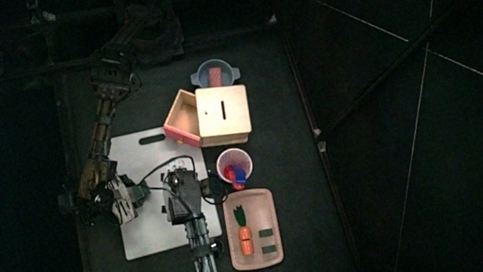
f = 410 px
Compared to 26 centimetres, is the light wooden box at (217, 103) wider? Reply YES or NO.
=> NO
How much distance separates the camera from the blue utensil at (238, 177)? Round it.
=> roughly 109 centimetres
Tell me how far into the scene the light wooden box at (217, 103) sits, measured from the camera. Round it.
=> roughly 119 centimetres
